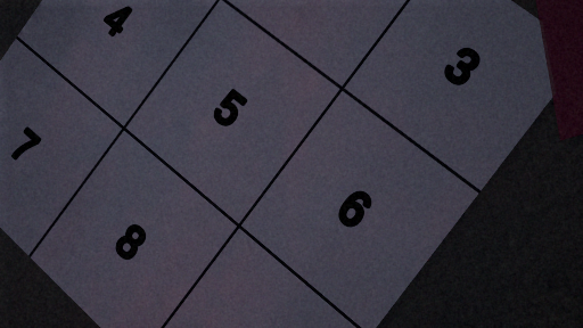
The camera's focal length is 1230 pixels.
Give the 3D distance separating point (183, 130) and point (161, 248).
0.043 m.
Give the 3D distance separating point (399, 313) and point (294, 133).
0.072 m.
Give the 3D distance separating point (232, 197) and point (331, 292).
0.049 m.
